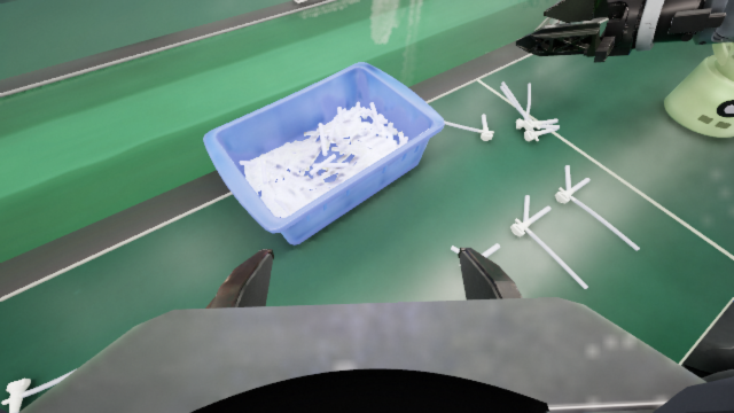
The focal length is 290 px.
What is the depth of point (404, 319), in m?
0.021
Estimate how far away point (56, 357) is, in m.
0.229
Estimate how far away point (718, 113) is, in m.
0.335
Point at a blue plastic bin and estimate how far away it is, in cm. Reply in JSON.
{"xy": [361, 83], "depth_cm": 35.0}
